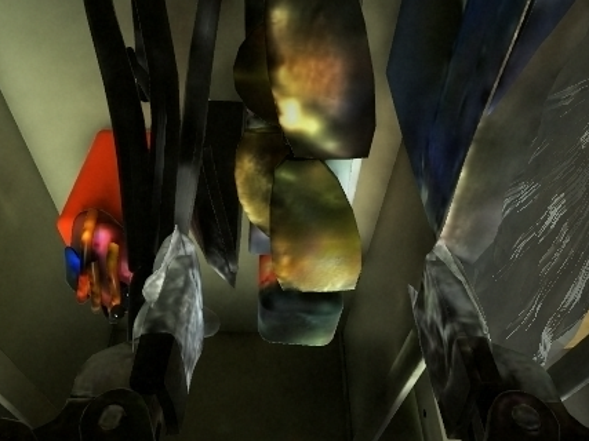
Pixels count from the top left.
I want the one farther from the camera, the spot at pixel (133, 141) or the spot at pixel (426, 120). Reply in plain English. Given the spot at pixel (133, 141) and the spot at pixel (426, 120), the farther one from the lens is the spot at pixel (426, 120).
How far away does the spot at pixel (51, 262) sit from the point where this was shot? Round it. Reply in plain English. The camera is separated from the spot at pixel (51, 262) by 45cm.
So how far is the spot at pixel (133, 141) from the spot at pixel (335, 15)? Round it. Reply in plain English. The segment joining the spot at pixel (133, 141) and the spot at pixel (335, 15) has a length of 9cm.
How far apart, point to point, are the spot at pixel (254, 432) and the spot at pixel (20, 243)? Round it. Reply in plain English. Between the spot at pixel (254, 432) and the spot at pixel (20, 243), the distance is 35cm.
